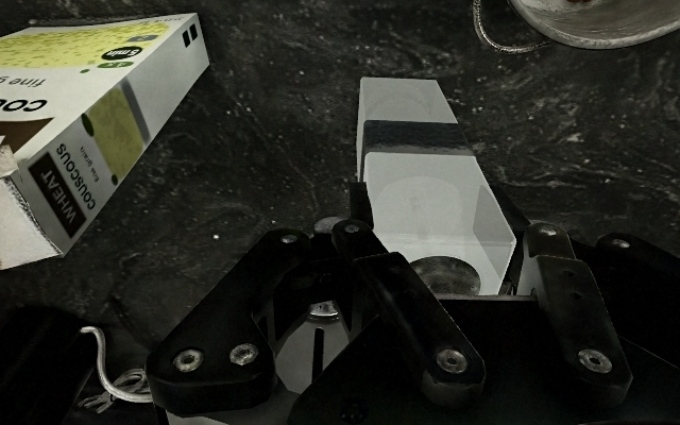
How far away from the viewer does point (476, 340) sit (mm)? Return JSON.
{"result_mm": 87}

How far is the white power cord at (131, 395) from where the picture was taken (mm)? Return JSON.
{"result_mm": 335}

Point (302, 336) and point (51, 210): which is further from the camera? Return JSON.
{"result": "point (302, 336)"}

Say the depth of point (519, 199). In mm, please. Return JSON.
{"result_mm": 303}

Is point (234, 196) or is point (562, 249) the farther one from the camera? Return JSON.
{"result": "point (234, 196)"}

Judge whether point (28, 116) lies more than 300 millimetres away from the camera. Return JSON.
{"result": false}

